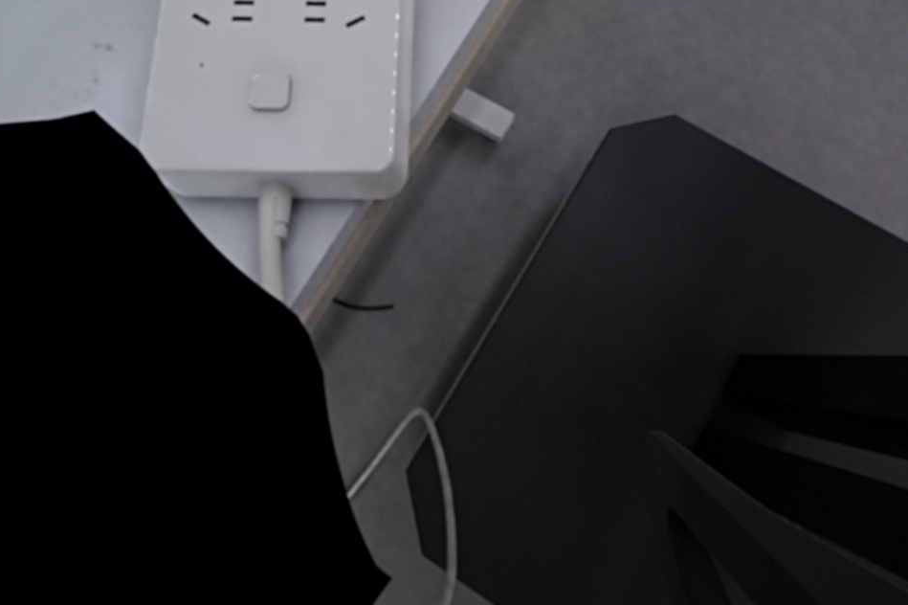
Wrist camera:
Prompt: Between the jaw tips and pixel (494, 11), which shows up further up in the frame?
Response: Pixel (494, 11).

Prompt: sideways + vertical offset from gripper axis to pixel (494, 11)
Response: Right: 2 centimeters, up: 9 centimeters.

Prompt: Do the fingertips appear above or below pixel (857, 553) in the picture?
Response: Above.

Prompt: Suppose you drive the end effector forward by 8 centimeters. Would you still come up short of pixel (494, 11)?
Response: Yep.

